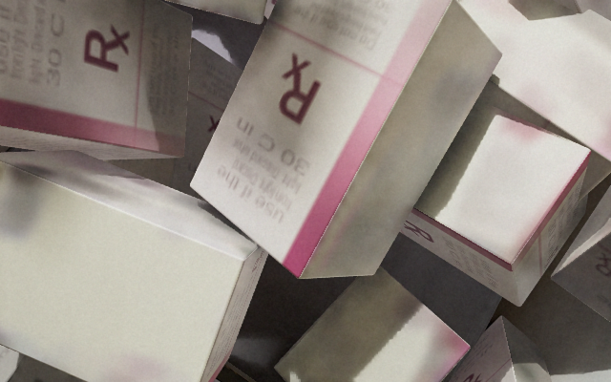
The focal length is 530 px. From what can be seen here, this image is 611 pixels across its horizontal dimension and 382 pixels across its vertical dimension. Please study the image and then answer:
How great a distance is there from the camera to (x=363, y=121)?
18.2 centimetres

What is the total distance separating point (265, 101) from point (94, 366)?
118mm

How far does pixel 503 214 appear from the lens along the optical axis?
215mm

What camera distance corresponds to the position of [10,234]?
0.19 meters

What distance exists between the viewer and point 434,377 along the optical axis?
0.25 meters

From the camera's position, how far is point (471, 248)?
225mm

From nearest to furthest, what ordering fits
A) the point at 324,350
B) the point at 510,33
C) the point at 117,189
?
the point at 117,189 → the point at 510,33 → the point at 324,350

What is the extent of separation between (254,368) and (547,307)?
208 millimetres

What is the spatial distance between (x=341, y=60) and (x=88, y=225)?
4.24 inches

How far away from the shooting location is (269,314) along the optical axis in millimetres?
346

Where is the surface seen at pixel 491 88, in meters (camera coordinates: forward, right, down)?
(0.228, 0.080, -0.044)

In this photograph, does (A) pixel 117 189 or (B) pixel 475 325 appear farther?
(B) pixel 475 325

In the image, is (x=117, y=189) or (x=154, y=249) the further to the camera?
(x=117, y=189)

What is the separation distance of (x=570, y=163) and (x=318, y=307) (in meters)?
0.19

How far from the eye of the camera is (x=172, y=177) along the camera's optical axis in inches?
10.72

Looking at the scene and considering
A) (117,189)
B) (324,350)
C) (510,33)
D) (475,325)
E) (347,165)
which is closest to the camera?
(347,165)

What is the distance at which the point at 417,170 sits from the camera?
8.49 inches

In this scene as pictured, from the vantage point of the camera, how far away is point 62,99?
20.3 centimetres

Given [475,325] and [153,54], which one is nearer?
[153,54]

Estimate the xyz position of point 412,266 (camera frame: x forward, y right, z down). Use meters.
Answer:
(0.354, 0.072, 0.051)

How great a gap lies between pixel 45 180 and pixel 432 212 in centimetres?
15.2

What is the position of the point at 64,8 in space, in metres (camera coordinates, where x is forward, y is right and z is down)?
(0.203, -0.092, -0.070)
